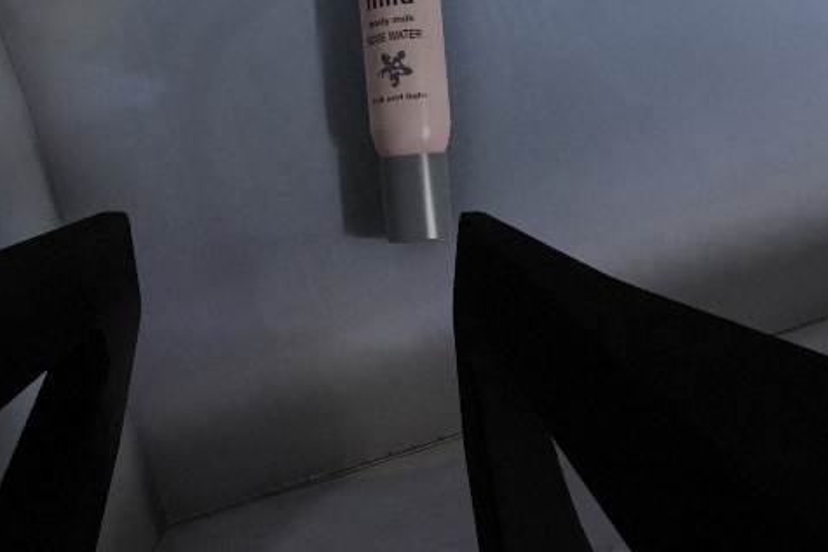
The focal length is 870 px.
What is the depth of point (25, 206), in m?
0.20
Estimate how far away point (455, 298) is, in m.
0.10
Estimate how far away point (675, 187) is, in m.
0.22
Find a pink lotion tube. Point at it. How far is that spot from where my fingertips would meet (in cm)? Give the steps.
Where the fingertips would meet: at (295, 260), depth ≈ 10.2 cm
Pink lotion tube: at (412, 16), depth ≈ 20.4 cm
Ahead = object depth − fingertip depth = 20.4 − 10.2 = 10.2 cm
Right of the fingertips ≈ 2.1 cm
Down from the fingertips ≈ -5.2 cm
Distance = √(ahead² + right² + down²) = √(10.2² + 2.1² + (-5.2)²) = 11.6 cm
